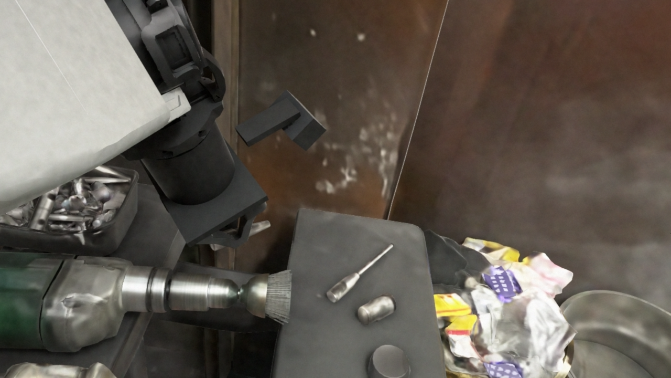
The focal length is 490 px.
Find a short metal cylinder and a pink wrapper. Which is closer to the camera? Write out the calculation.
Short metal cylinder: at (385, 307), depth ≈ 51.5 cm
Pink wrapper: at (525, 271), depth ≈ 77.1 cm
Depths: 51.5 < 77.1
Answer: short metal cylinder
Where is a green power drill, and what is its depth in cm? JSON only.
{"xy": [34, 284], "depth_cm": 42.1}
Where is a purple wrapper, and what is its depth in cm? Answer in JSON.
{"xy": [506, 370], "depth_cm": 64.3}
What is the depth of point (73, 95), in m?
0.174
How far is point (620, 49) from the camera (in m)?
0.637
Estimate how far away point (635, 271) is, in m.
0.850
